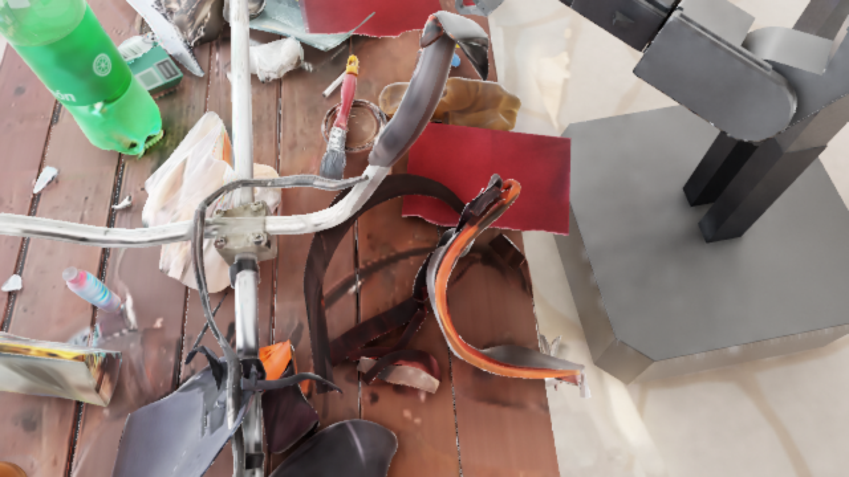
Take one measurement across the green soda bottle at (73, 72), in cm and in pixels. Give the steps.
Actual size ~ 9.7 cm
Edge pixels: (50, 92), (112, 41)
Apparent size = sqrt((112 - 50)**2 + (92 - 41)**2) = 80 px
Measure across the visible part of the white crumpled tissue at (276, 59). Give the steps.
Actual size ~ 5.2 cm
Edge pixels: (272, 42), (281, 76)
Apparent size = sqrt((281 - 272)**2 + (76 - 42)**2) = 35 px
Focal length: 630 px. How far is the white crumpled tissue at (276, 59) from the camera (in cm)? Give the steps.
Depth = focal length * actual size / apparent size = 630 * 5.2 / 35 = 93.6 cm
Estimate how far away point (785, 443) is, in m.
1.423
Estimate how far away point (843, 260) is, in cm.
135.7
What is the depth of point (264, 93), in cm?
94.1
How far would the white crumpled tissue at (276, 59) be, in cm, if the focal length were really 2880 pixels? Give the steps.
Depth = focal length * actual size / apparent size = 2880 * 5.2 / 35 = 427.9 cm
